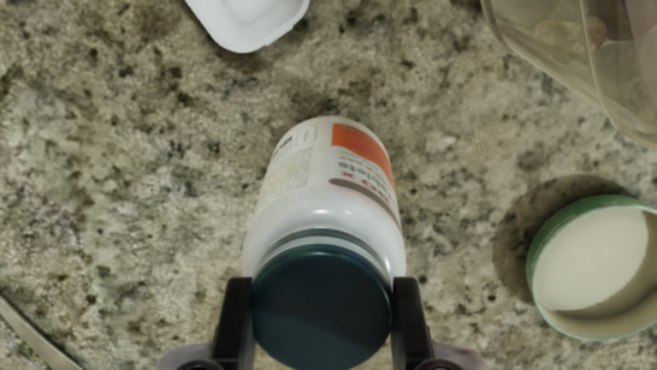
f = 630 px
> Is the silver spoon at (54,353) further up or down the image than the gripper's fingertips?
down
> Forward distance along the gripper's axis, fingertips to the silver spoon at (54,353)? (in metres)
0.109 m
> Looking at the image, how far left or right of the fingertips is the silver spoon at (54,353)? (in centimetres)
left 13.7 cm
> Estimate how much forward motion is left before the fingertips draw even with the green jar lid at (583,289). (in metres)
0.117 m
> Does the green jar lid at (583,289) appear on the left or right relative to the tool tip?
right
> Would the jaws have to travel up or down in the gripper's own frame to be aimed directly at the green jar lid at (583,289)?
down
